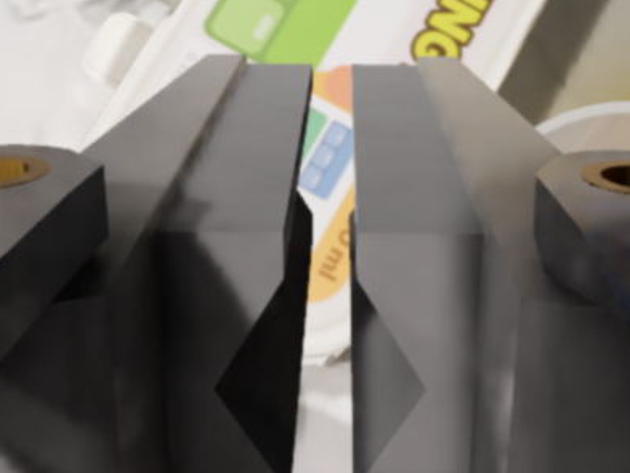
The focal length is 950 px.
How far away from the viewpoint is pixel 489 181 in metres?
0.062

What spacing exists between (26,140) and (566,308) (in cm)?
31.1

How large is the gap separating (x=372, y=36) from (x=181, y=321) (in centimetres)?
19.9

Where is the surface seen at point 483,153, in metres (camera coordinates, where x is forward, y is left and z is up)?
(0.069, -0.012, 0.006)

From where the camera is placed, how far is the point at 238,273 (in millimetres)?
57

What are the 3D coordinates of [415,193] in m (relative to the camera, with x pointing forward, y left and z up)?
(0.063, -0.007, 0.003)

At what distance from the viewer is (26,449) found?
0.153 ft

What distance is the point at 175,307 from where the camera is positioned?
58mm

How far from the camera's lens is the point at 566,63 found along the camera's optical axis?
343 millimetres

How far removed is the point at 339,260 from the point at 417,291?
0.179 metres

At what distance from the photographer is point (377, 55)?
0.807 ft

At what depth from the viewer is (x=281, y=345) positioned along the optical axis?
77 mm

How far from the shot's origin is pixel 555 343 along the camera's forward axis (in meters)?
0.044

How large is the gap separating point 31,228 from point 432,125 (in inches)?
1.86

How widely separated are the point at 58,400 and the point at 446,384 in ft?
0.081

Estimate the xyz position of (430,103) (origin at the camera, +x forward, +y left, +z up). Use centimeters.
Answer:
(8.9, -1.1, 1.3)

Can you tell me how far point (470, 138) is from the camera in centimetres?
7.3
